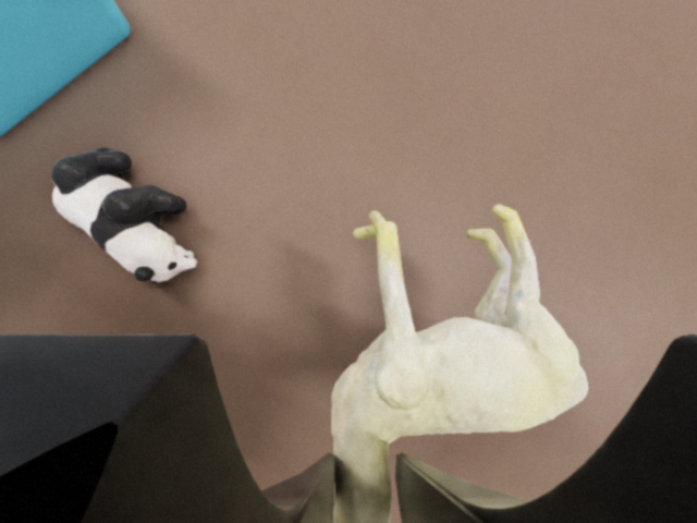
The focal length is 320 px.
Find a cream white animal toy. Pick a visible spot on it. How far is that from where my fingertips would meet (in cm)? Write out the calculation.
Where the fingertips would meet: at (362, 464), depth ~ 11.4 cm
Cream white animal toy: at (373, 410), depth ~ 11.0 cm
Forward = object depth - fingertip depth = 11.0 - 11.4 = -0.4 cm
Right of the fingertips ~ 0.3 cm
Down from the fingertips ~ -2.1 cm
Straight-line distance = sqrt(forward**2 + right**2 + down**2) = sqrt((-0.4)**2 + 0.3**2 + (-2.1)**2) = 2.2 cm
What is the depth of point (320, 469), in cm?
8.4
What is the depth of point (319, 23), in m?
0.24
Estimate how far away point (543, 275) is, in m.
0.22
